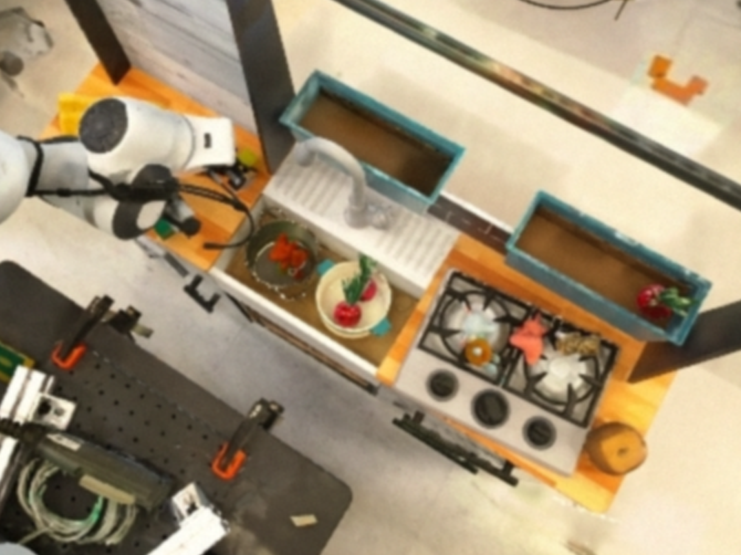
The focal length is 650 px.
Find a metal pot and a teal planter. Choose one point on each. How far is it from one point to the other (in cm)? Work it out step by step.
Metal pot: pixel (254, 261), depth ~ 118.0 cm
Teal planter: pixel (325, 108), depth ~ 101.5 cm
Difference in the image plane ~ 27.0 cm
Depth difference = 118.0 - 101.5 = 16.5 cm
Distance = sqrt(difference in the image plane**2 + depth difference**2) = sqrt(27.0**2 + 16.5**2) = 31.6 cm
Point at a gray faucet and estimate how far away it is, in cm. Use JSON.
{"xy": [336, 152], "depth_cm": 89.8}
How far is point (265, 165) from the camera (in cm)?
109.7
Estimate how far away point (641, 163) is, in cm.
173.2
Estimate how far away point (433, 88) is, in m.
1.811
